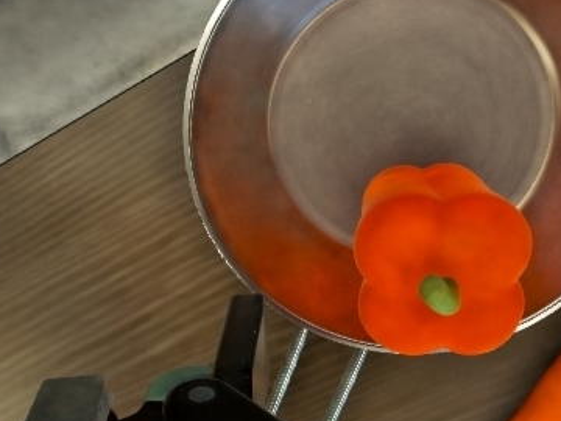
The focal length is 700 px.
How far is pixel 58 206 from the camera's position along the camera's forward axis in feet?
0.79

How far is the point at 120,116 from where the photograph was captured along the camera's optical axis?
22.8cm

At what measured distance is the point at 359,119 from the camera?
0.731ft

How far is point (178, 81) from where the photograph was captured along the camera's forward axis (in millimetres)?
224

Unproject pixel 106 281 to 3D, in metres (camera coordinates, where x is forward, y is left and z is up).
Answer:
(0.247, 0.062, -0.025)

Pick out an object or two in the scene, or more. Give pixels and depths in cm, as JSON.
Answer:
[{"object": "orange bell pepper", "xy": [440, 248], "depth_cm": 17.4}]

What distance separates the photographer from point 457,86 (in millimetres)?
218

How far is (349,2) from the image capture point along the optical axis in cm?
21.1

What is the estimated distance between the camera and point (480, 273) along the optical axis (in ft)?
0.57

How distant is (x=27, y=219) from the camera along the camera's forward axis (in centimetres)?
24.2
